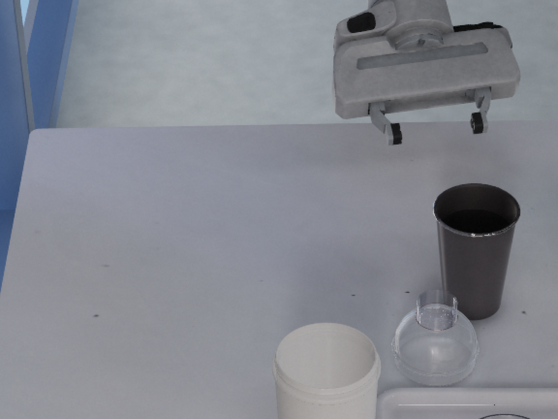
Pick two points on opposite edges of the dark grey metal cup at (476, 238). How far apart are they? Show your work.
Real size ~ 14.3 cm
Endpoints: (476, 183), (476, 319)
Apparent size = 319 - 183 = 136 px
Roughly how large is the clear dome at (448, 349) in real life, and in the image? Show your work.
Real size ~ 8.6 cm
Endpoints: (404, 317), (473, 367)
Apparent size = sqrt((473 - 404)**2 + (367 - 317)**2) = 85 px
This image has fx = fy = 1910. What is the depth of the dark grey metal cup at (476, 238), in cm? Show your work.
Depth = focal length * real size / apparent size = 1910 * 14.3 / 136 = 200.8 cm
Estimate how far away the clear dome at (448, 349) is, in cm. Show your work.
Depth = focal length * real size / apparent size = 1910 * 8.6 / 85 = 193.2 cm
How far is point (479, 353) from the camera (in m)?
1.97
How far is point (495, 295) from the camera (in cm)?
199.1
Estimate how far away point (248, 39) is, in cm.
388.7
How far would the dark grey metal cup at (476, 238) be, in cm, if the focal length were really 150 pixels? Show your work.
Depth = focal length * real size / apparent size = 150 * 14.3 / 136 = 15.8 cm
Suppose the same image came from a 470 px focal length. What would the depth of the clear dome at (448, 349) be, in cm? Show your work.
Depth = focal length * real size / apparent size = 470 * 8.6 / 85 = 47.6 cm
